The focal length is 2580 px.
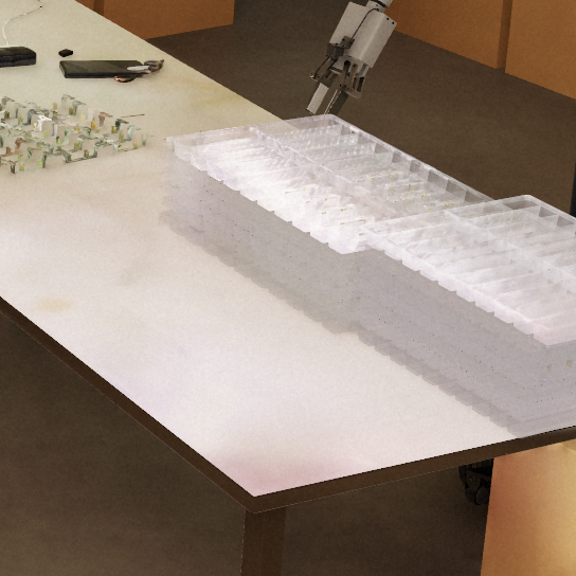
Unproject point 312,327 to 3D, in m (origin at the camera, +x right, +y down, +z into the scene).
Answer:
(0.039, 0.063, 4.085)

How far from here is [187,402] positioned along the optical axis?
3.789 metres

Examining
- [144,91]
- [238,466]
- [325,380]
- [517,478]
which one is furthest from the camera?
[144,91]

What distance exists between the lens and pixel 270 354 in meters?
3.976

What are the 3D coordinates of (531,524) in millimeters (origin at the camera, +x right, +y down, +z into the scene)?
(420, 409, 4457)

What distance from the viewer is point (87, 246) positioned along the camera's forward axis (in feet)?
14.235

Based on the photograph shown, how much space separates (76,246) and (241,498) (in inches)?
35.80

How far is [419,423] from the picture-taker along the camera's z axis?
378.3 centimetres

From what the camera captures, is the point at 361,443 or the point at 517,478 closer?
the point at 361,443

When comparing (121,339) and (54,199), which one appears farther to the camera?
(54,199)

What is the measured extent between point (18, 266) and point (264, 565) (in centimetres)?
78.7

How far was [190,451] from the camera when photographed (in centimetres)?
365.8

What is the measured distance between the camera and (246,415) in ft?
12.347

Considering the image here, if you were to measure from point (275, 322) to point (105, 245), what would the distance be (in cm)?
40.6

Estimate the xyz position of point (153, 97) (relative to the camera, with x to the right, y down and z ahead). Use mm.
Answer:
(-267, -376, 5101)

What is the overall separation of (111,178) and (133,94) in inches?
19.38

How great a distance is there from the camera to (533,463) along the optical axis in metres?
4.422

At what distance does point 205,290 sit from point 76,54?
1270 millimetres

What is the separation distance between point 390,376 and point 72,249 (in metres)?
0.677

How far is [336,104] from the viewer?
460.9 centimetres

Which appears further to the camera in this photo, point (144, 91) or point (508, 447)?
point (144, 91)

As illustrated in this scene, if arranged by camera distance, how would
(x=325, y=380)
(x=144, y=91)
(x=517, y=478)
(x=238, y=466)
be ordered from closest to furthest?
(x=238, y=466), (x=325, y=380), (x=517, y=478), (x=144, y=91)

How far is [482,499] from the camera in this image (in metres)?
5.087
